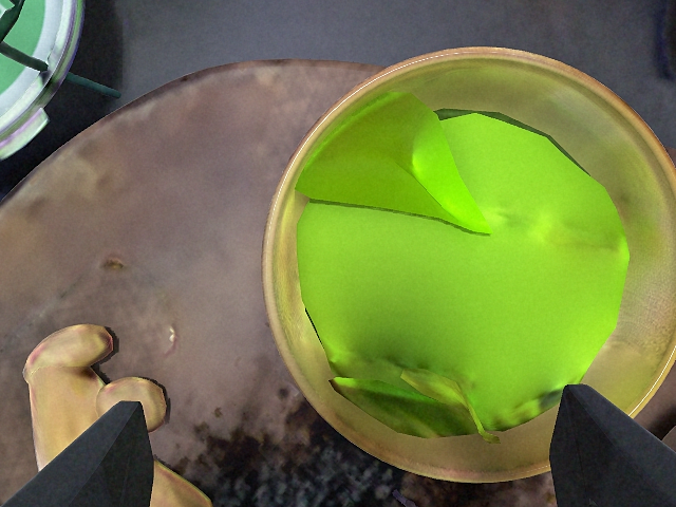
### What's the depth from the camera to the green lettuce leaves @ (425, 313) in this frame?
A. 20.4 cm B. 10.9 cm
A. 20.4 cm

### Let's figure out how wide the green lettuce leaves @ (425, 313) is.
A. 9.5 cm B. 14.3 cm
A. 9.5 cm

